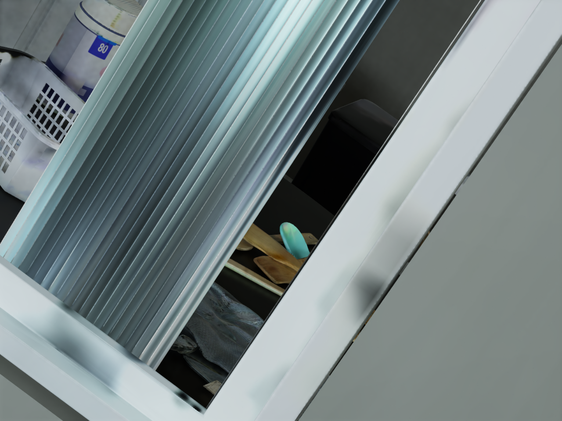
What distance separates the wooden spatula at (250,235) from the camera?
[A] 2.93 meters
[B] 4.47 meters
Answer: [A] 2.93 meters
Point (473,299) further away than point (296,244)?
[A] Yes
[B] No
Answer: [B] No
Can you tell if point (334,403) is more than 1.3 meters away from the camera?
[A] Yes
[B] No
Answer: [A] Yes
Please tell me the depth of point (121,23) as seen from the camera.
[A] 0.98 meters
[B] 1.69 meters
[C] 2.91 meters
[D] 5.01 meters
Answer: [C] 2.91 meters
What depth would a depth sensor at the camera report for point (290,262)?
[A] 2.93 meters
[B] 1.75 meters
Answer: [A] 2.93 meters
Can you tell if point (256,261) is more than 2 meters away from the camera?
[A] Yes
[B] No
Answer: [A] Yes
